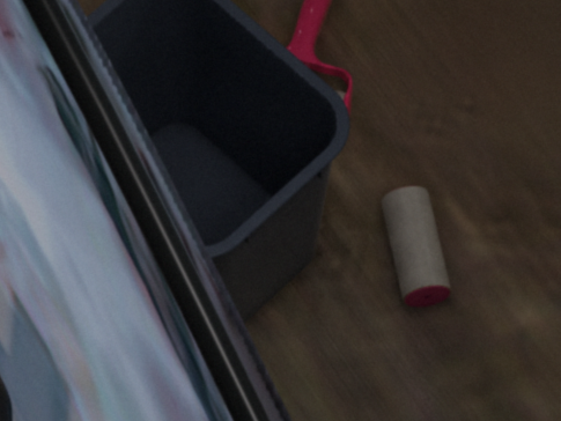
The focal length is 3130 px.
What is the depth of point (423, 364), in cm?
273.9
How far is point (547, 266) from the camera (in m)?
2.774
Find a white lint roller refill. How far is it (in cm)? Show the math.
Location: (421, 252)
Edges: (402, 187), (429, 305)
Span in pixels = √((429 - 402)² + (305 - 187)²) = 121 px
True span ≈ 10.7 cm
Depth = focal length × true span / span in pixels = 3130 × 10.7 / 121 = 276.8 cm
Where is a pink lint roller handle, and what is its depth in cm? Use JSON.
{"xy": [304, 47], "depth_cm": 283.3}
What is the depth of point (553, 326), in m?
2.748
